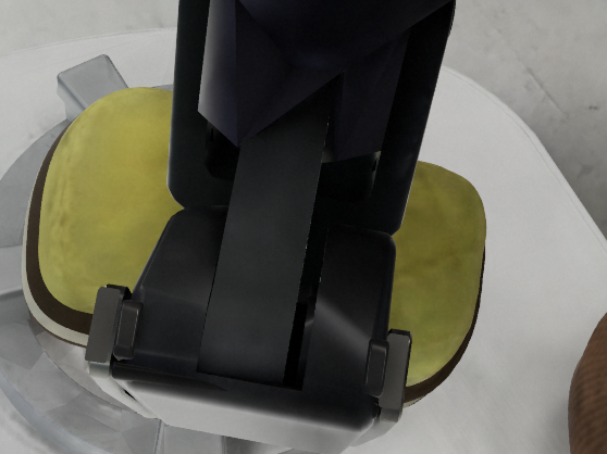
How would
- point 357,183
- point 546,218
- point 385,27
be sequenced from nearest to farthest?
point 385,27 < point 357,183 < point 546,218

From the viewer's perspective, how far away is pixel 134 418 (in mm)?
314

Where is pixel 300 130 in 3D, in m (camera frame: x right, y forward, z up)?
(0.000, 0.131, 0.011)

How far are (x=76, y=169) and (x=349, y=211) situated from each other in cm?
6.6

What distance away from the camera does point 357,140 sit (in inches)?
5.13

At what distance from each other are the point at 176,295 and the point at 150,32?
0.956 feet

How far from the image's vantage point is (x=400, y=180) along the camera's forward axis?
165mm

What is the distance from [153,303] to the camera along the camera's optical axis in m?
0.125

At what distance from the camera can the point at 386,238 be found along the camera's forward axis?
0.134 m

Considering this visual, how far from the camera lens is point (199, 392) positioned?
126 mm

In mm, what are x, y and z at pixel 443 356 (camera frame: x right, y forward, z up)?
(26, 221, -24)

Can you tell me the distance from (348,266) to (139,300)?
2.3 centimetres

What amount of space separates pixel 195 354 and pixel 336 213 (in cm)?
5.1

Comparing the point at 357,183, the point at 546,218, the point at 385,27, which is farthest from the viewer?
the point at 546,218

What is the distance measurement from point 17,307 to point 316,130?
0.208 metres

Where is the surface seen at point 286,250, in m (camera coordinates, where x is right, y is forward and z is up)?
(-0.002, 0.128, -0.003)

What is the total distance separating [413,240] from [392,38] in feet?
0.328

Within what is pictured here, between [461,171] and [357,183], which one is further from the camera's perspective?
[461,171]

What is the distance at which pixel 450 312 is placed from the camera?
219 mm

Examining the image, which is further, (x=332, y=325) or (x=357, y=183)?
(x=357, y=183)

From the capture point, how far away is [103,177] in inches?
8.42

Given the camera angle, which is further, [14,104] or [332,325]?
[14,104]

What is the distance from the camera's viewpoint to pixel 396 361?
12.5cm
